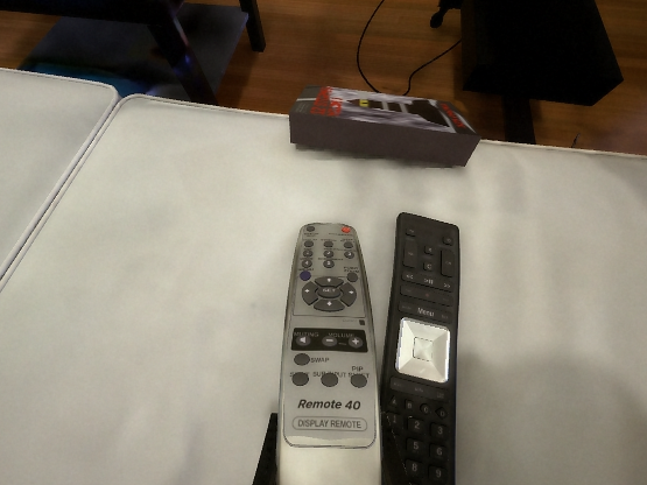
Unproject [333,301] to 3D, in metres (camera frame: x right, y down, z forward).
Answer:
(0.005, 0.030, 0.129)

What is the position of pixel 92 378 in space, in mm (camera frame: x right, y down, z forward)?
(-171, 99, 183)

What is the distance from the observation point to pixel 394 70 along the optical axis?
38.30 inches

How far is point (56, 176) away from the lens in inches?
10.28

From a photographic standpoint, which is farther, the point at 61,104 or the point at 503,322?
the point at 61,104

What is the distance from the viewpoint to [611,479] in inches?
6.40

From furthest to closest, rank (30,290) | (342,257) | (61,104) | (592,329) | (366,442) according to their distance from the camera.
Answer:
(61,104), (30,290), (592,329), (342,257), (366,442)

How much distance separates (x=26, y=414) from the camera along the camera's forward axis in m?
0.180

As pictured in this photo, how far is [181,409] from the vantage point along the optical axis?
174mm

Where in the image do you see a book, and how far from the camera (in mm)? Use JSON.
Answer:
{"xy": [410, 118], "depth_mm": 222}

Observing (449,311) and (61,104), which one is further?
(61,104)

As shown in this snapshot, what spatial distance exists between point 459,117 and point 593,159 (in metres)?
0.160

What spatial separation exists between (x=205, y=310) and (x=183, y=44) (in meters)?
0.705

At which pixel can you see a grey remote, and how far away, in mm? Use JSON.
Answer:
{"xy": [343, 342], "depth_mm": 114}

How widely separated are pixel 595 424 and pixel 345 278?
0.653 ft

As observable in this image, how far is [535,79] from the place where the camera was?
690mm

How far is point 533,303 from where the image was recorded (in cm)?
19.0

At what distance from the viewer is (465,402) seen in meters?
0.173

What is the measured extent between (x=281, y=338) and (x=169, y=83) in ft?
3.163
